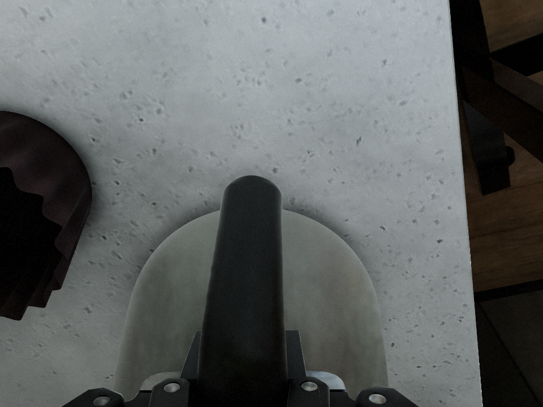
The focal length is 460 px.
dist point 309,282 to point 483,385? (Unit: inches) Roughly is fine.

approximately 43 inches

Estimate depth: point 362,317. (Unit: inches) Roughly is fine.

approximately 9 inches

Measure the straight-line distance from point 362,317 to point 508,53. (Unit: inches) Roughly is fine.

approximately 39 inches

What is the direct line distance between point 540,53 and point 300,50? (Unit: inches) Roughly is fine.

approximately 39 inches

